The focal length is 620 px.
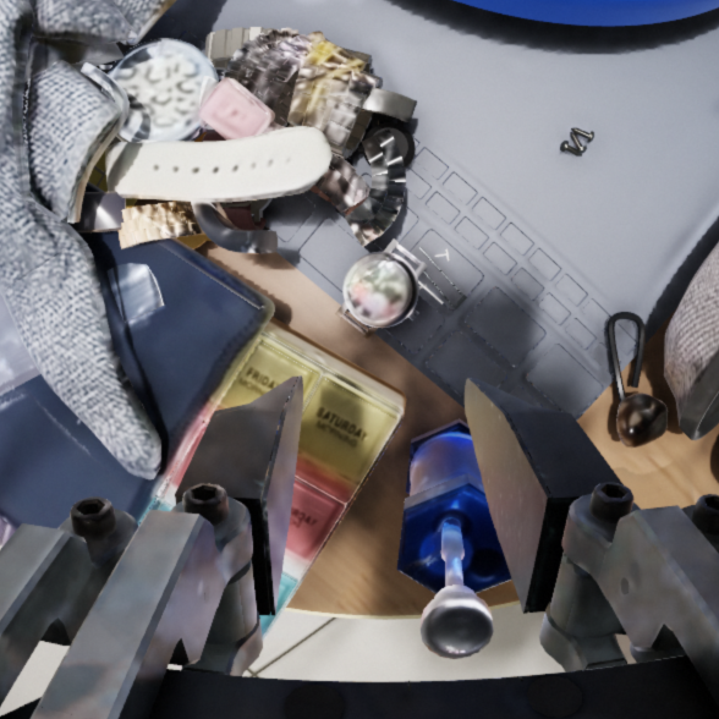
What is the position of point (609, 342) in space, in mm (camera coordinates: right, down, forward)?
(93, -6, 217)

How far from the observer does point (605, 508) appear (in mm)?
67

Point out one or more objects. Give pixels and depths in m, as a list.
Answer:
- white watch strap (193,174): 0.192 m

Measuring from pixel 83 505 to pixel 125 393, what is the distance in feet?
0.44

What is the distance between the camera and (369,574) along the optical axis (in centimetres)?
25.4

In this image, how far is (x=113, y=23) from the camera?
0.531ft

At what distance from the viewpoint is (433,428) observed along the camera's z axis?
23.9 centimetres

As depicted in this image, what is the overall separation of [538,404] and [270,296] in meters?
0.11

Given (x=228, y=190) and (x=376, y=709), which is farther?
(x=228, y=190)

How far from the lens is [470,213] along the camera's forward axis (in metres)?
0.22

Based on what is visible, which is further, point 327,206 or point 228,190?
point 327,206

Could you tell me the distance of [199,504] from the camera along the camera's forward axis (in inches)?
2.58

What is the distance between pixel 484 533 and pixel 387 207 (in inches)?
4.16

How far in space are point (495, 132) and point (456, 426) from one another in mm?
111

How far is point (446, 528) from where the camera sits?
16.7 cm

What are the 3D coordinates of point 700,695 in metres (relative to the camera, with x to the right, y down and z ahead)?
(0.029, 0.029, 0.041)

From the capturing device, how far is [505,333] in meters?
0.23

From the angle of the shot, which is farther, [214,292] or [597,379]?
[597,379]
